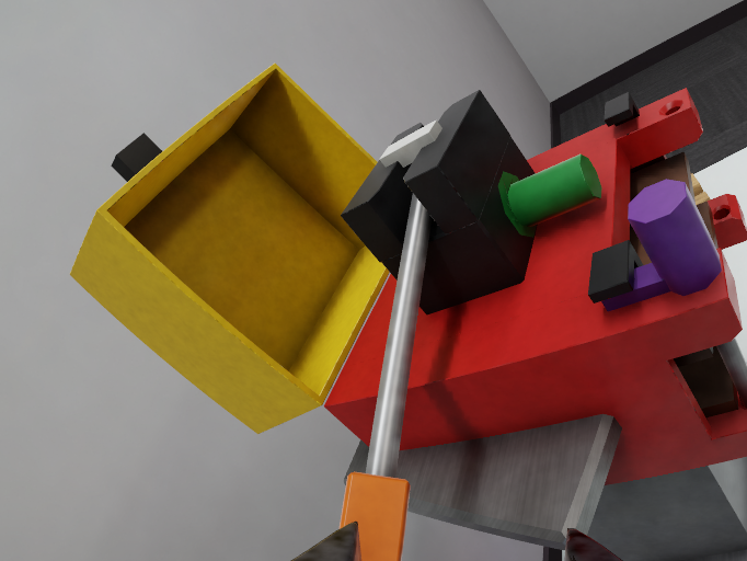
fingertip-to-orange-handled rod located at (379, 510) lateral offset: 2cm to the left
fingertip-to-green cylinder located at (538, 189) lateral offset: 3cm to the right
fingertip-to-surface at (612, 251) lateral offset: 4cm to the right
